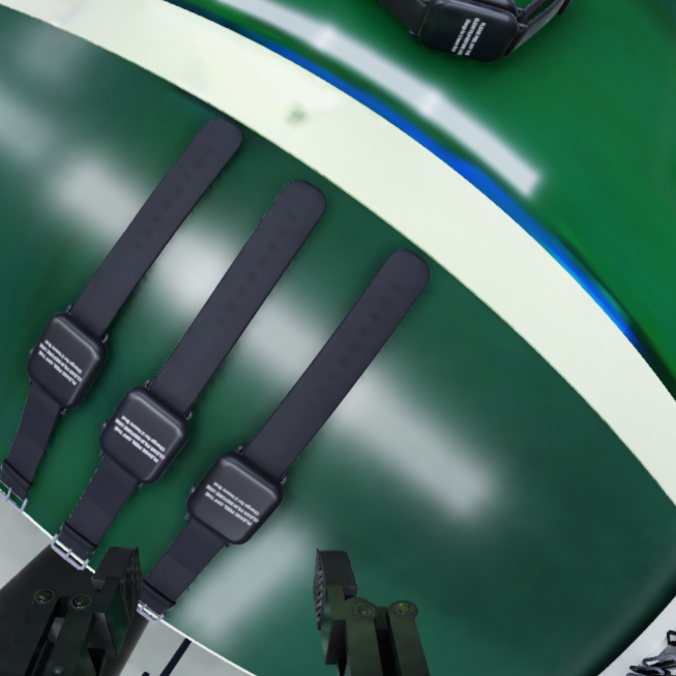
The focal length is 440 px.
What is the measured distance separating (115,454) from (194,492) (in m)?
0.04

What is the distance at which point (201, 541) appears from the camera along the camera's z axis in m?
0.20

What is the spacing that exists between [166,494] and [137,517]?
0.079 feet

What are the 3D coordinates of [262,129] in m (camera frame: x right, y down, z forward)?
(-0.032, -0.095, 0.184)

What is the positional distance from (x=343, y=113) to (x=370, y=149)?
0.02m

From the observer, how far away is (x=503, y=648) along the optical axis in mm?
220

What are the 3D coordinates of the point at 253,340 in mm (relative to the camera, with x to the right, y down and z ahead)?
(-38, 1, 196)

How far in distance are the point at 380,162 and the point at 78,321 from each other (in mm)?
160

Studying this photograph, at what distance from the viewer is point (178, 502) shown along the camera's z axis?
0.20 m

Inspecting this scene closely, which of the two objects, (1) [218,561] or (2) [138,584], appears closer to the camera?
(2) [138,584]

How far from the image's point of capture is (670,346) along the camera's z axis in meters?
0.21

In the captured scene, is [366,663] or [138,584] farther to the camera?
[138,584]

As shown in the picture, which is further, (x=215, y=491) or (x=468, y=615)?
(x=468, y=615)

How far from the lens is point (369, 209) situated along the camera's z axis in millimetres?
192

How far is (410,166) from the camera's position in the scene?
7.42 inches

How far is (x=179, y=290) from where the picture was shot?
0.19 meters

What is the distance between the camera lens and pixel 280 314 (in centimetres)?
19.5
